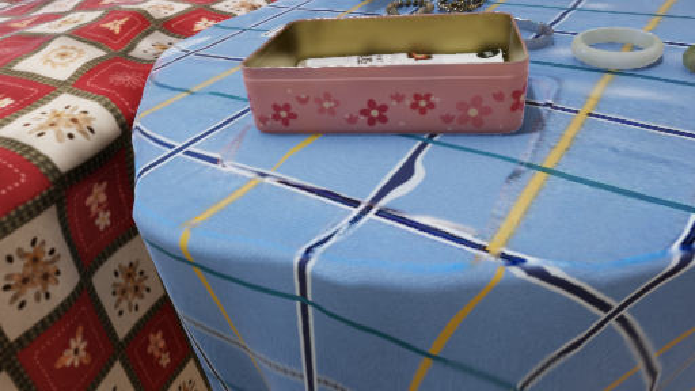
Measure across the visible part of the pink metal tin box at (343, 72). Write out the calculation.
Physical size ≈ 19.6 cm
Opposite edges: (241, 72), (529, 72)
Apparent size = 529 - 241 = 288 px
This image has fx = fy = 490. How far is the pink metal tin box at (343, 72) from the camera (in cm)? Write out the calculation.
Distance = focal length × physical size / apparent size = 490 × 19.6 / 288 = 33.3 cm
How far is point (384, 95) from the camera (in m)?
0.343
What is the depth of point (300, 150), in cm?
36.2
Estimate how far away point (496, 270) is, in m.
0.251
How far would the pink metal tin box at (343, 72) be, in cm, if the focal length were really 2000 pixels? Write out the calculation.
Distance = focal length × physical size / apparent size = 2000 × 19.6 / 288 = 136.1 cm
